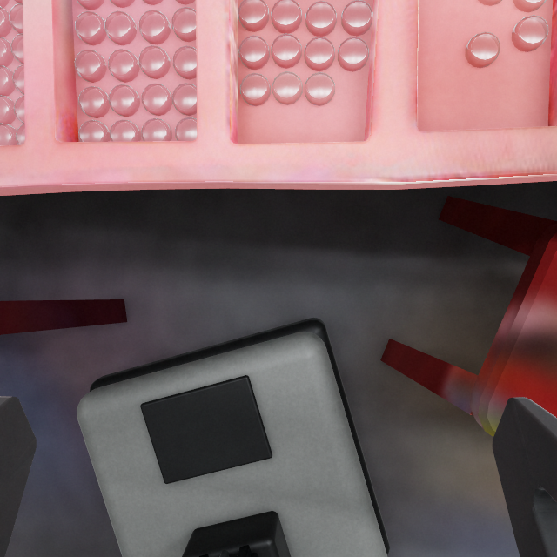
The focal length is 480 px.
**Question:** What's the left-right separation from the fingertips to the small clear disc at (x=484, y=50)? Round it. Answer in a sentence.
**Answer:** Relative to the jaws, the side-to-side position of the small clear disc at (x=484, y=50) is 9 cm right.

**Question:** how far r the fingers from the clear bead at (x=251, y=92)
Round it. Reply in plain English.
**Answer:** Distance from the fingertips to the clear bead at (x=251, y=92): 17 cm.

**Question:** In the direction the gripper is pointing, how far off is the small clear disc at (x=484, y=50)? Round it. Answer in a sentence.
**Answer:** The fingertips would come level with the small clear disc at (x=484, y=50) after a forward move of 17 cm.

**Question:** Which side of the fingers is the spot at (x=48, y=168) on, and how far over? Round it. Answer in a sentence.
**Answer:** Measured left/right from the fingertips, the spot at (x=48, y=168) sits 10 cm left.

**Question:** Camera view: the spot at (x=479, y=103) left or right of the gripper? Answer in a sentence.
**Answer:** The spot at (x=479, y=103) lies to the gripper's right.

**Question:** Exercise: find the lateral displacement from the fingertips to the spot at (x=200, y=156). Round it. Answer in a sentence.
**Answer:** Laterally, the spot at (x=200, y=156) lies away from the gripper tips by 3 cm left.

